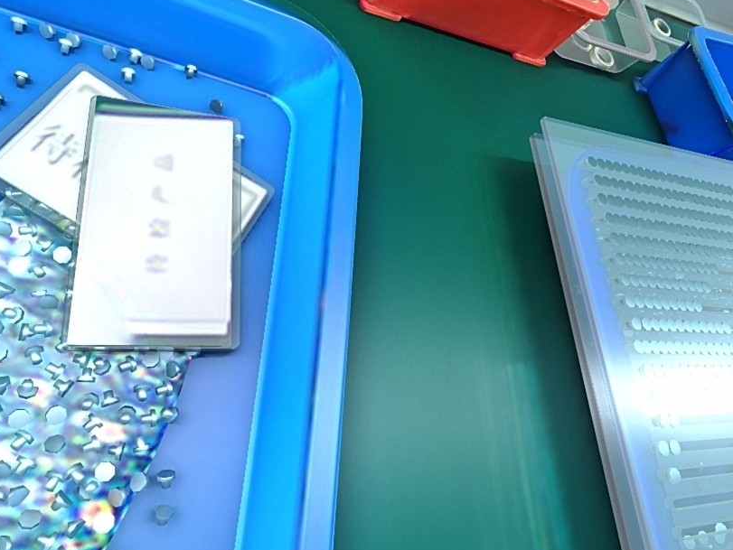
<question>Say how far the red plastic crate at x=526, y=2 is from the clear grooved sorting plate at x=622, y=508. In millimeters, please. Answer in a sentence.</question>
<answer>I get 266 mm.</answer>
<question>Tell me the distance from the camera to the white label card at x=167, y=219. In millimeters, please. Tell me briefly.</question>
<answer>180 mm, roughly.</answer>
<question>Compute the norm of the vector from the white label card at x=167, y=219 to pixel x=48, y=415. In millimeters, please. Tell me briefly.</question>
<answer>Just about 77 mm.</answer>
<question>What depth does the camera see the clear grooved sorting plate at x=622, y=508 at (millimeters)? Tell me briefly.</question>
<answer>About 202 mm from the camera.</answer>
